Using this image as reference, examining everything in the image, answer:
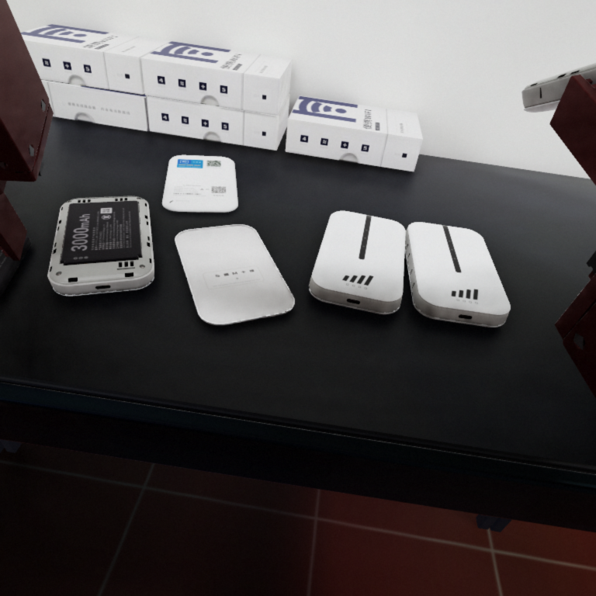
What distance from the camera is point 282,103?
48.0 cm

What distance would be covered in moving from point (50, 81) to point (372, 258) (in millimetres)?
402

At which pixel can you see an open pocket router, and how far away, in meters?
[131,278], 0.278 meters

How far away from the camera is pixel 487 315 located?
287 mm

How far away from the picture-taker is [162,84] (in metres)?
0.454

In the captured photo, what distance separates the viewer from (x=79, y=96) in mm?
471

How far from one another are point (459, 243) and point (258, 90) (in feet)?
0.835

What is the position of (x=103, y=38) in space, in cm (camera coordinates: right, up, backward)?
(-21.1, 28.1, -48.4)

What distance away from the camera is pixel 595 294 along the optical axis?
12.9 centimetres

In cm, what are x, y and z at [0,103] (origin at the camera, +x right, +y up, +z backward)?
(-10.9, 7.1, -16.4)

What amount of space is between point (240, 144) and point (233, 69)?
0.072 meters

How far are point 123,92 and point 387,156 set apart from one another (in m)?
0.284

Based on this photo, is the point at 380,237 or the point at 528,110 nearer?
the point at 528,110

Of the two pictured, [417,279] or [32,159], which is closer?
[32,159]

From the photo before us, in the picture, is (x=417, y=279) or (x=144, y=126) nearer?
(x=417, y=279)

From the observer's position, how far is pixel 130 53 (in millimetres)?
447

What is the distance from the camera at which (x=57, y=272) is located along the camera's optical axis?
0.892 ft

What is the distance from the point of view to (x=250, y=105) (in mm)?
457
